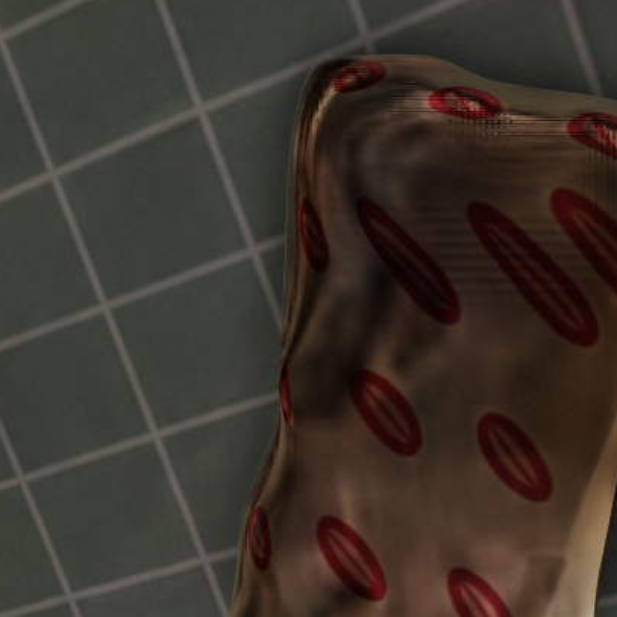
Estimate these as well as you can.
(1) Estimate the distance from the camera to the snack packet located at <417, 404>.
A) 10.5 inches B) 18.5 inches C) 57.8 inches D) 32.7 inches
Solution: A)
(2) Is the surface at <543, 479> farther from the camera than the surface at <18, 229>, or is it the other way around?
A) the surface at <18, 229> B) the surface at <543, 479>
Solution: A)
(3) From where this photo was taken, how far away is the surface at <482, 440>?
A) 5.7 inches B) 1.8 inches C) 10.3 inches D) 3.2 inches
Solution: C)
(4) Estimate the camera's range to the surface at <6, 228>.
A) 8.5 inches B) 13.3 inches C) 20.9 inches D) 5.4 inches
Solution: B)
(5) Length of the straight line joining the surface at <256, 258> and the snack packet located at <417, 404>?
A) 1.3 inches B) 2.8 inches
Solution: B)
(6) what is distance between the surface at <2, 349> and the surface at <543, 479>
A) 6.6 inches B) 29.6 inches C) 14.0 inches
Solution: A)
(7) Camera distance of the surface at <256, 258>?
A) 5.6 inches B) 59.6 inches C) 27.2 inches D) 12.4 inches
Solution: D)
